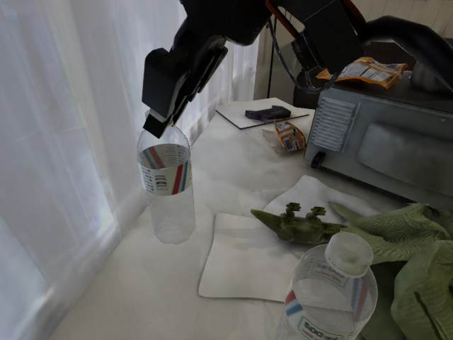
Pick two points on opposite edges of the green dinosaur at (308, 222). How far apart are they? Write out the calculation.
True span ≈ 14.4 cm
Opposite edges: (259, 219), (347, 226)
Apparent span = √((347 − 259)² + (226 − 219)²) = 88 px
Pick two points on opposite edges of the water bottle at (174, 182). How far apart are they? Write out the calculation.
True span ≈ 6.1 cm
Opposite edges: (144, 189), (192, 179)
Apparent span = √((192 − 144)² + (189 − 179)²) = 49 px
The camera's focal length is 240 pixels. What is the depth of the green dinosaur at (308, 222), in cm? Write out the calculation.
Distance from the camera = focal length × true span ÷ apparent span = 240 × 14.4 ÷ 88 = 39.3 cm
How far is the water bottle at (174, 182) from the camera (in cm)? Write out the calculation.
Distance from the camera = focal length × true span ÷ apparent span = 240 × 6.1 ÷ 49 = 29.9 cm
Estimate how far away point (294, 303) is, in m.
0.207
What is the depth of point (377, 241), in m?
0.361
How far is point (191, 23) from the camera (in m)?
0.179
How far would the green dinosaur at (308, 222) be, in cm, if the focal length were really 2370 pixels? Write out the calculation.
Distance from the camera = focal length × true span ÷ apparent span = 2370 × 14.4 ÷ 88 = 387.8 cm
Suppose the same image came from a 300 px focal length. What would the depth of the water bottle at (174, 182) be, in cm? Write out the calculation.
Distance from the camera = focal length × true span ÷ apparent span = 300 × 6.1 ÷ 49 = 37.3 cm
